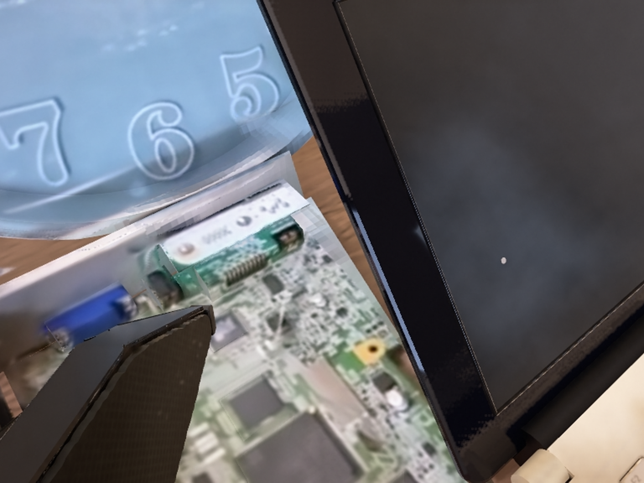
**Question:** Move the end effector until it points at the surface at x=59, y=35 — how far in each direction, sideways and vertical?
**Answer:** left by 136 millimetres and up by 30 millimetres

**Question:** Which way is the surface at x=621, y=370, left or right of the gripper jaws?
**Answer:** right

**Question:** In the gripper's own coordinates, how far up or down is the white keyboard bezel located at x=597, y=451 from its approach axis?
**Answer:** down by 77 millimetres

**Question:** 100 millimetres forward along the gripper axis — would that still leave it short of the surface at x=621, y=370? True or false?
**Answer:** false

**Question:** What distance lies between the surface at x=579, y=231 and the tips of the gripper?
**Answer:** 107 millimetres

